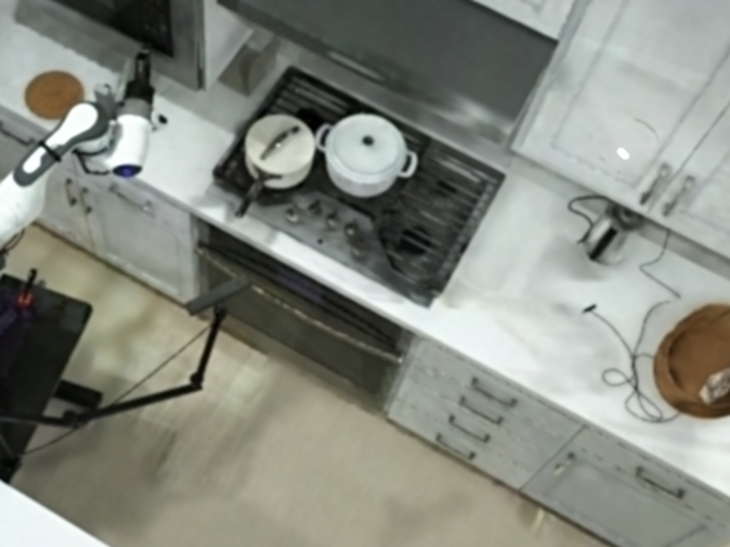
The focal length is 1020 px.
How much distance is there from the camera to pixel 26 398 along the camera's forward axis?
291.4 cm

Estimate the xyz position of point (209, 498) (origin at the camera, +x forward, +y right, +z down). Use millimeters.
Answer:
(3593, -549, 796)

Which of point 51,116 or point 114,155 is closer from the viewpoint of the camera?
point 114,155

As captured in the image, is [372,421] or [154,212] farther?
[372,421]

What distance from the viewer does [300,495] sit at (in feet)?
11.942

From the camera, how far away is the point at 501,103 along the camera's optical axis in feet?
7.449

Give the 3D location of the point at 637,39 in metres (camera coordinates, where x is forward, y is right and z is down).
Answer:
(2.161, 0.573, -0.494)

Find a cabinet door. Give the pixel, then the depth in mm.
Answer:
(686, 46), 2116 mm

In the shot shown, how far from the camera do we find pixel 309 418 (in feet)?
12.370

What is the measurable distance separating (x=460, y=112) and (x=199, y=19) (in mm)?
654

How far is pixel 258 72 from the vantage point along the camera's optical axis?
3.205m

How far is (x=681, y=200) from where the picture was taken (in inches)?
97.98

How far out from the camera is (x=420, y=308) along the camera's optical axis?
9.781 ft

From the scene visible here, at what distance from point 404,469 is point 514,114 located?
1.823 meters

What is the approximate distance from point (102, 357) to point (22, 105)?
1066 mm

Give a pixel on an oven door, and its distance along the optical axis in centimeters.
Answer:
(345,343), 331.4 centimeters

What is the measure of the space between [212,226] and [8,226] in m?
0.892

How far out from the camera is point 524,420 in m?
3.139
